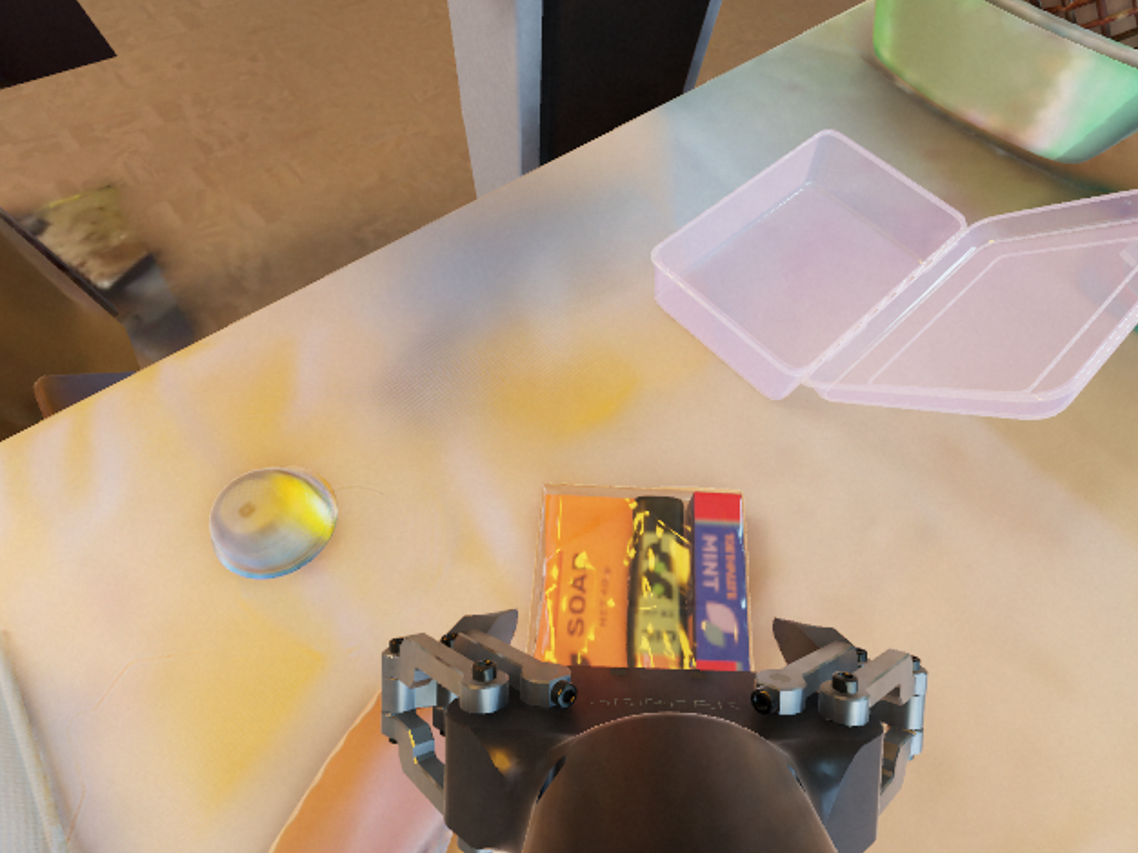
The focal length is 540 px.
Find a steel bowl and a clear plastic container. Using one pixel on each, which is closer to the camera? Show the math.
Steel bowl: pixel (244, 517), depth: about 23.9 cm
Clear plastic container: pixel (828, 306), depth: about 32.6 cm
Compare the depths: 23.9 < 32.6
Answer: steel bowl
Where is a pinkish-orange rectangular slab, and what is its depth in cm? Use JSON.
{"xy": [377, 815], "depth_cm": 20.1}
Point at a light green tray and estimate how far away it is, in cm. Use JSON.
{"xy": [1040, 108], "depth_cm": 35.7}
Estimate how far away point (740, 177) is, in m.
0.36
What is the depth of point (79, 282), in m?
1.01
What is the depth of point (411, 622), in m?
0.25
